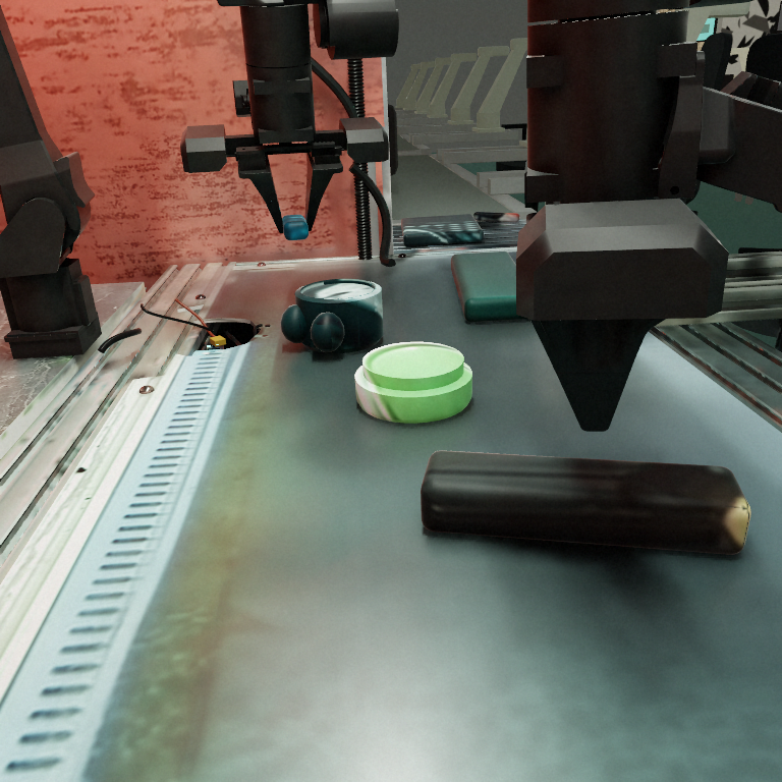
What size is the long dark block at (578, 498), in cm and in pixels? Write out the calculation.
Physical span ≈ 15.1 cm
Edges: (421, 487), (750, 512)
Span in pixels = √((750 - 421)² + (512 - 487)²) = 330 px
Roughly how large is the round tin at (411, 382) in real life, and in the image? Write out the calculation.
Physical span ≈ 8.1 cm
Edges: (355, 382), (472, 382)
Span in pixels = 472 - 355 = 117 px
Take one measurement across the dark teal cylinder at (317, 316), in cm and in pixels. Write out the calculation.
Physical span ≈ 8.6 cm
Edges: (282, 316), (382, 316)
Span in pixels = 382 - 282 = 100 px
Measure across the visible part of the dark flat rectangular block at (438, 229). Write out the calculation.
Physical span ≈ 11.5 cm
Edges: (402, 232), (480, 227)
Span in pixels = √((480 - 402)² + (232 - 227)²) = 78 px
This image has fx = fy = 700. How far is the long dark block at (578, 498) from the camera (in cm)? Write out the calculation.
Distance from the camera = focal length · physical span / span in pixels = 700 · 15.1 / 330 = 32.0 cm
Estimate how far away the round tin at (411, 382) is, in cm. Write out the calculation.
Distance from the camera = focal length · physical span / span in pixels = 700 · 8.1 / 117 = 48.5 cm
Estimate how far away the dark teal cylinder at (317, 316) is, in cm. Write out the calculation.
Distance from the camera = focal length · physical span / span in pixels = 700 · 8.6 / 100 = 60.2 cm
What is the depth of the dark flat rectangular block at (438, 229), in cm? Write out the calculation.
Distance from the camera = focal length · physical span / span in pixels = 700 · 11.5 / 78 = 103.2 cm
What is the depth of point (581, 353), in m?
0.273
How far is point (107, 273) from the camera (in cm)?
94.7
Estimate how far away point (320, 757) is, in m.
0.241
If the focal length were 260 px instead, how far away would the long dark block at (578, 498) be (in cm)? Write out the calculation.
Distance from the camera = focal length · physical span / span in pixels = 260 · 15.1 / 330 = 11.9 cm
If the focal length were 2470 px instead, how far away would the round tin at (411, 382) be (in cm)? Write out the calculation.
Distance from the camera = focal length · physical span / span in pixels = 2470 · 8.1 / 117 = 171.0 cm
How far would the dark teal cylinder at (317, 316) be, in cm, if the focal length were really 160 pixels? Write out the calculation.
Distance from the camera = focal length · physical span / span in pixels = 160 · 8.6 / 100 = 13.8 cm
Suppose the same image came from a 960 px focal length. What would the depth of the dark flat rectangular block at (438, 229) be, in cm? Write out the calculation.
Distance from the camera = focal length · physical span / span in pixels = 960 · 11.5 / 78 = 141.5 cm
